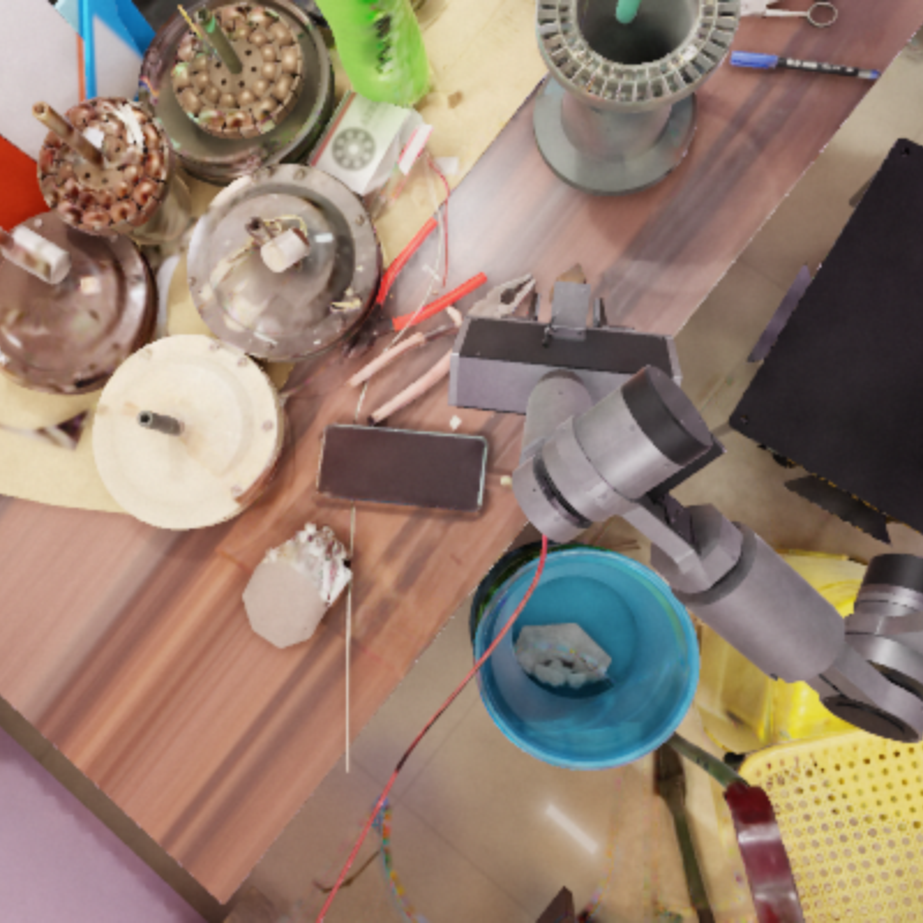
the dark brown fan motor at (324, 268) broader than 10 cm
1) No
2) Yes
2) Yes

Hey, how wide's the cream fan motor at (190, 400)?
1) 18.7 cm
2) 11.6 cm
1) 18.7 cm

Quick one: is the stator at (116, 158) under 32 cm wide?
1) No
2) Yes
2) Yes

